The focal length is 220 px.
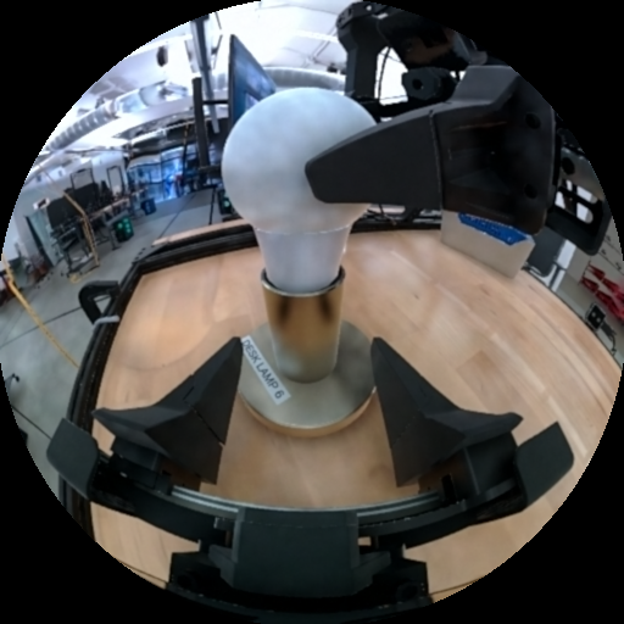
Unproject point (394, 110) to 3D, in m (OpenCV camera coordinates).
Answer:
(0.047, -0.116, 0.080)

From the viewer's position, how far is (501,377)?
5.38 inches

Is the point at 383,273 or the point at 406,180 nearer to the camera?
the point at 406,180

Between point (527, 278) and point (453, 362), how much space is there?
37.3cm

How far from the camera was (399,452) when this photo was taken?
0.241 feet

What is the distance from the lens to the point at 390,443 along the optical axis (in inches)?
3.24

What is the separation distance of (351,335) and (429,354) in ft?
0.240

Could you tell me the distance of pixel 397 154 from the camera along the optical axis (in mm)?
39

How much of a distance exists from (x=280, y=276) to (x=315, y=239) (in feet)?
0.071

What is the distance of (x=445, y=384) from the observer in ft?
0.456

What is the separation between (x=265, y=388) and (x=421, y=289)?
20.8 cm

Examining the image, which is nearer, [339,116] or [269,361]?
[339,116]

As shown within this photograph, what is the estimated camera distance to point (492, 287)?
0.252 metres

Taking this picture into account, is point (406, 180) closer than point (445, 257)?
Yes

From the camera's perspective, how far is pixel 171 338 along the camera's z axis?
172 millimetres

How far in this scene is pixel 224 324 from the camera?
18.8 centimetres

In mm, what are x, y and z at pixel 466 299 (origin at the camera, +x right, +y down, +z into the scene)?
(193, -16, 224)
